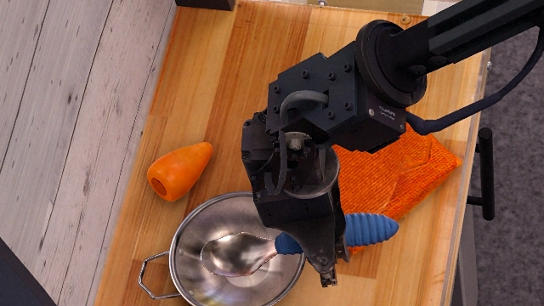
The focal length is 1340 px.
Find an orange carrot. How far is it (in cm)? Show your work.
Location: (179, 178)
Edge pixels: (156, 192), (206, 142)
Size in pixels = sqrt((206 - 156)**2 + (192 - 142)**2) = 71 px
Actual size ~ 5.3 cm
Depth = focal length * actual size / size in pixels = 1340 * 5.3 / 71 = 100.0 cm
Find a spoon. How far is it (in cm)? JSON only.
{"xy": [244, 245], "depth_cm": 92.2}
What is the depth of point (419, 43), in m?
0.686
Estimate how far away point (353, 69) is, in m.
0.706
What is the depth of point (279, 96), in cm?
74.9
